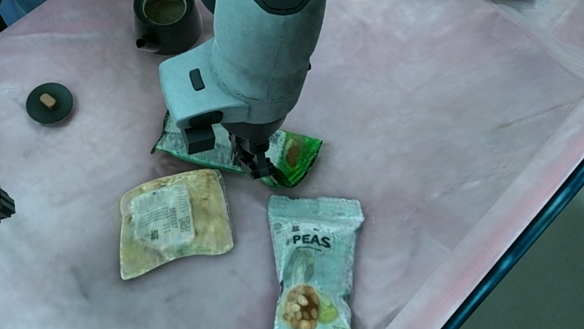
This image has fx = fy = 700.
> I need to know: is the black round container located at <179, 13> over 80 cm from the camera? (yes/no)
yes
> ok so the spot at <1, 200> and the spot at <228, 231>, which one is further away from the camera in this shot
spot at <228, 231>
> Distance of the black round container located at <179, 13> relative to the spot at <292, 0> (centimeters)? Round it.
52
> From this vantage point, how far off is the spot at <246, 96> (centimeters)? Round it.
61
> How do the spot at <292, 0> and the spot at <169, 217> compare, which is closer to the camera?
spot at <292, 0>
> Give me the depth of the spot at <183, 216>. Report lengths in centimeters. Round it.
86
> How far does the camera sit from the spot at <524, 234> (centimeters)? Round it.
91
